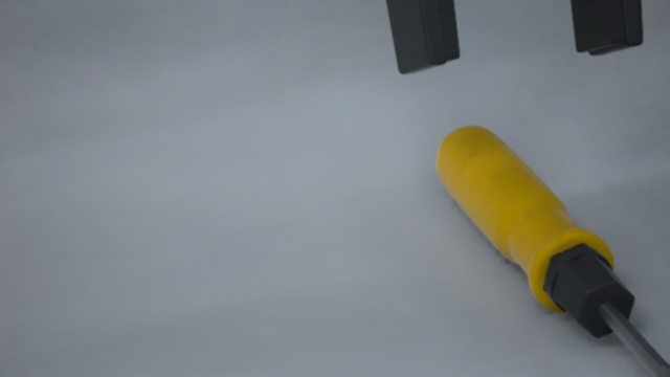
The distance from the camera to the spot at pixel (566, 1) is 74 centimetres.
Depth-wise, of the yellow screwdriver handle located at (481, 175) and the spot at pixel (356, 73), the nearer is the yellow screwdriver handle located at (481, 175).
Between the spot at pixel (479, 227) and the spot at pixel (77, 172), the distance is 11 centimetres.
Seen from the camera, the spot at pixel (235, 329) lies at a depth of 57 centimetres.
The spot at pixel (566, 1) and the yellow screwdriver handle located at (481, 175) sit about 16 centimetres from each other.
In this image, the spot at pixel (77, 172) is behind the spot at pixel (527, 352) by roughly 10 centimetres.
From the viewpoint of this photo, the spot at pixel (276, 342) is 56 centimetres away.
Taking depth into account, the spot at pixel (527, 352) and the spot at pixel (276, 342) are 5 centimetres apart.
